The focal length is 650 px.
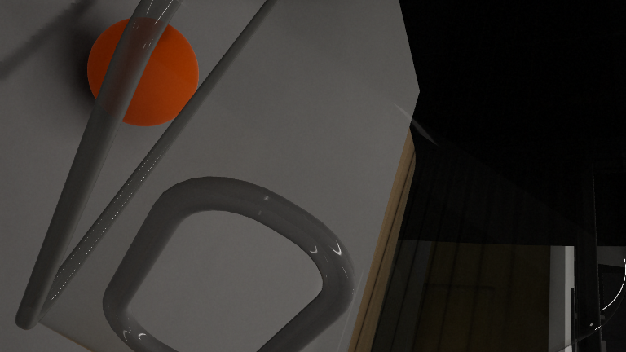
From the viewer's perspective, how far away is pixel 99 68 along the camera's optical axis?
0.229 meters

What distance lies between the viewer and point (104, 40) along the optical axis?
0.758 ft

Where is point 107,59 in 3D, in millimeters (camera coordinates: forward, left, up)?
(228, 72, 41)

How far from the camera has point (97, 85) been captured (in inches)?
9.14

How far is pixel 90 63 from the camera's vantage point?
0.234 m

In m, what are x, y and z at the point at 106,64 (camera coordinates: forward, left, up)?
(0.228, 0.072, 0.039)

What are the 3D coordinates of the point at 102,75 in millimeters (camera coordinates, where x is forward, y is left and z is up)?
(229, 74, 35)

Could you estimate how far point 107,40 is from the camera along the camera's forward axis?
23.0 centimetres

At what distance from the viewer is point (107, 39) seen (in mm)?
230

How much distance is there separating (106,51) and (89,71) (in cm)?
1.2

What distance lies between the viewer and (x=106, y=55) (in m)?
0.228

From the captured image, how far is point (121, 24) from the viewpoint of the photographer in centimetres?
23.3

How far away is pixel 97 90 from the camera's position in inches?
9.20
